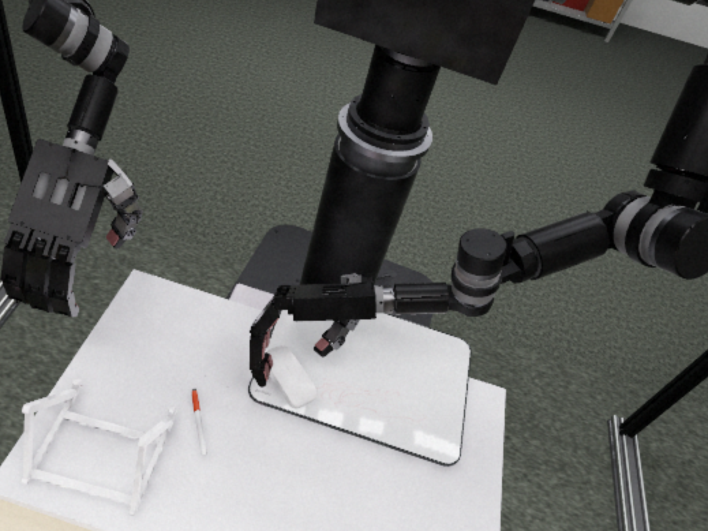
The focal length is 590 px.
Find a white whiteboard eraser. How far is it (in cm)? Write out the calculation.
Position in the image: (287, 371)
Opposite edges: (271, 349), (307, 403)
Apparent size = √((307 − 271)² + (403 − 349)²) = 65 px
Real size ≈ 12.4 cm
Distance from the camera = focal length × real size ÷ apparent size = 590 × 12.4 ÷ 65 = 112.6 cm
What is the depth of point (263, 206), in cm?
244.1
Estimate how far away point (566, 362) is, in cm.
217.8
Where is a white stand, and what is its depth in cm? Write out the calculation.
Position in the image: (70, 483)
Opposite edges: (24, 423), (156, 462)
Apparent size = √((156 − 24)² + (462 − 423)²) = 138 px
Real size ≈ 20.8 cm
Distance from the camera = focal length × real size ÷ apparent size = 590 × 20.8 ÷ 138 = 88.9 cm
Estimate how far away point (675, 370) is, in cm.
224.9
